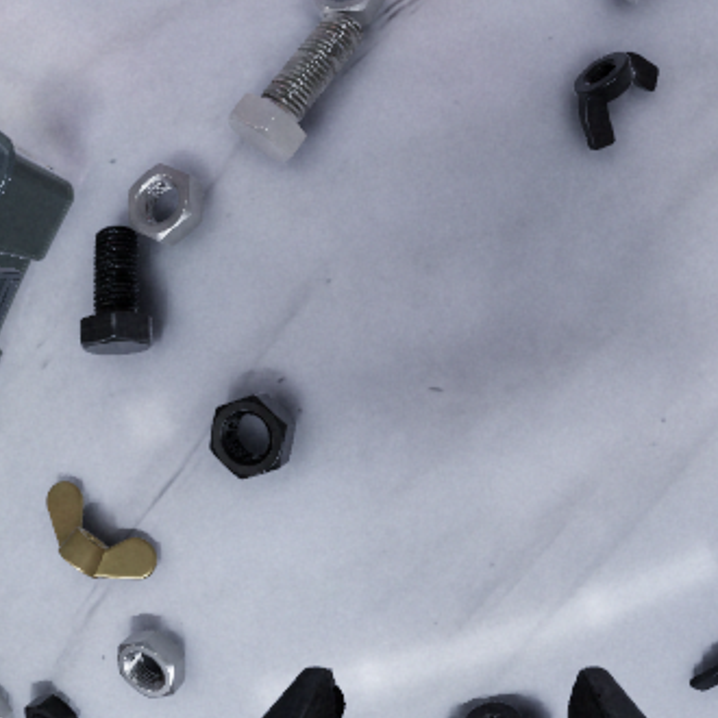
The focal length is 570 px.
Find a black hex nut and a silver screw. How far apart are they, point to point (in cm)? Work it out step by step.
Black hex nut: at (270, 416), depth ≈ 16.0 cm
Silver screw: at (307, 64), depth ≈ 15.8 cm
Offset across the image ≈ 10.8 cm
Depth offset = 16.0 - 15.8 = 0.2 cm
Straight-line distance = sqrt(offset across the image^2 + depth offset^2) = sqrt(10.8^2 + 0.2^2) = 10.8 cm
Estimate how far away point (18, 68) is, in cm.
18.3
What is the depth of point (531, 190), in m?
0.170
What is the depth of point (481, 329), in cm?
17.0
